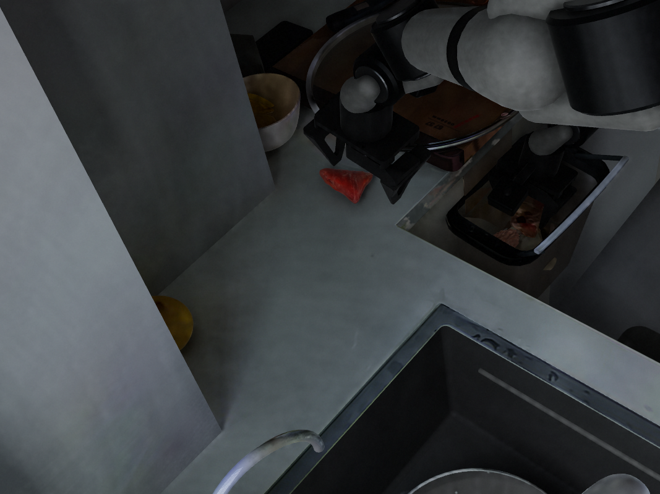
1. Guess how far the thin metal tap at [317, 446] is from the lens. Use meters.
0.677
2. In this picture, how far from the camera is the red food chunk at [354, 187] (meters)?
1.146
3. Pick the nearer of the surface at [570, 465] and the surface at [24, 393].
surface at [24, 393]
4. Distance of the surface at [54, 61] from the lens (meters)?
0.837
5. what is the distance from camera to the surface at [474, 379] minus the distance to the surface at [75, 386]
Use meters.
0.303
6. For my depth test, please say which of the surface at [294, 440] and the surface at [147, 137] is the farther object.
surface at [147, 137]
